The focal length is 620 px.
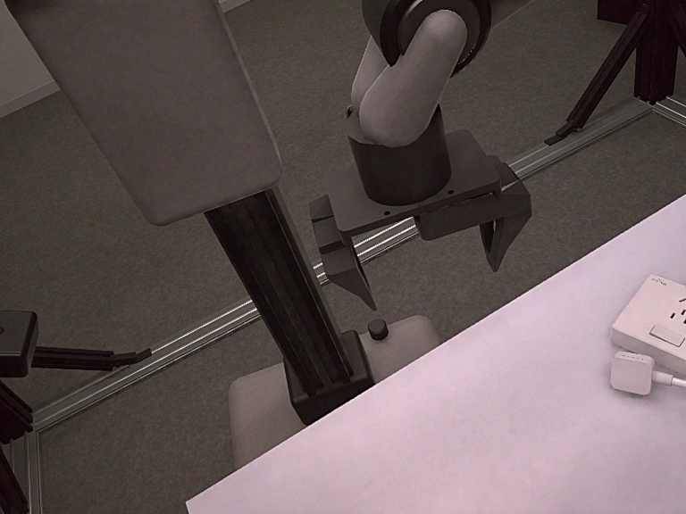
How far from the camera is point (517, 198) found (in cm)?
37.9

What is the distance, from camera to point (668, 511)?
530mm

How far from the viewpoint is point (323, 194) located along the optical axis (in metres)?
2.066

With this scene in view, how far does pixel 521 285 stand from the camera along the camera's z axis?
1571 millimetres

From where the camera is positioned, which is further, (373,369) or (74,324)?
(74,324)

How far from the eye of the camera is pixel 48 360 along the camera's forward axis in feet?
5.180

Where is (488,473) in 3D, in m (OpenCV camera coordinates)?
(0.139, 0.207, 0.594)

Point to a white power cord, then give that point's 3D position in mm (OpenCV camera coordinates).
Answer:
[641, 375], at (286, 113, 594)

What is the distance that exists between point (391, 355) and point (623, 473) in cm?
72.6

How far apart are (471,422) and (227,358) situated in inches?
44.19

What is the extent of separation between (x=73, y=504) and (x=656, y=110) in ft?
6.368

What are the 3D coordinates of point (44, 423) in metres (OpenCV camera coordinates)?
(-0.792, 0.442, 1.646)

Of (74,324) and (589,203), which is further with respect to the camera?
(74,324)

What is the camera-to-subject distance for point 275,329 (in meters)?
1.013

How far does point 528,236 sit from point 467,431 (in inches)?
44.88

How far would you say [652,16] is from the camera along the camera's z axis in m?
1.734

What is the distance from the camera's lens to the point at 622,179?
173.9cm

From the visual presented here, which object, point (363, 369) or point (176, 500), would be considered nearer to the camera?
point (363, 369)
